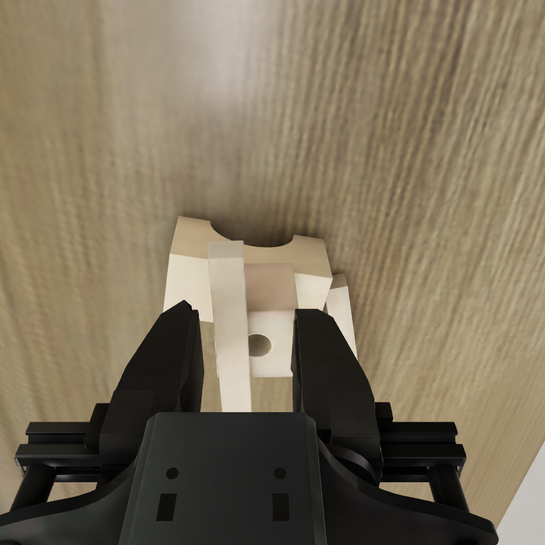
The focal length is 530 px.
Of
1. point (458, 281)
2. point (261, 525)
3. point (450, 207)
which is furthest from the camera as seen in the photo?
point (458, 281)

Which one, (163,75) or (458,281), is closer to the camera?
(163,75)

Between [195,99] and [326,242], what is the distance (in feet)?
0.263

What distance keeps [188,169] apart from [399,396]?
16.6cm

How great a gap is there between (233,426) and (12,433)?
253 millimetres

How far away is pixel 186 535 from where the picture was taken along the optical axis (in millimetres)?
69

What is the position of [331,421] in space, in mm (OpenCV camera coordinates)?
(13, 32, 112)

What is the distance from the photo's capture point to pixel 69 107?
0.192m

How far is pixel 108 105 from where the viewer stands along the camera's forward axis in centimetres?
19.2

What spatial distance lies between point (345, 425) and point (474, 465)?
247mm

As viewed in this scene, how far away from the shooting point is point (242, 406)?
0.586ft

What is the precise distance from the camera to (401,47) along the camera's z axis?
18.5 cm

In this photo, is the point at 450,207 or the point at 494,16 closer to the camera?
the point at 494,16

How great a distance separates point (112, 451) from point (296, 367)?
0.046m

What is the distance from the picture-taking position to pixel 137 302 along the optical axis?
24.2cm

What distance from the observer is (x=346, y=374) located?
0.124 meters

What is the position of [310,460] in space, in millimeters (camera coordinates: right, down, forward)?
(6, 29, 80)

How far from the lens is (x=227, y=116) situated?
19.6 cm

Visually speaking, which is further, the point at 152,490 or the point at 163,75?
the point at 163,75

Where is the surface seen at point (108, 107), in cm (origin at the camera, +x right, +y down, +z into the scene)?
(-6.0, -6.0, 19.3)

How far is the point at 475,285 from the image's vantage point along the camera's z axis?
0.243 meters

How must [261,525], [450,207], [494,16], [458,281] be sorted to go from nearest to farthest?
[261,525] < [494,16] < [450,207] < [458,281]
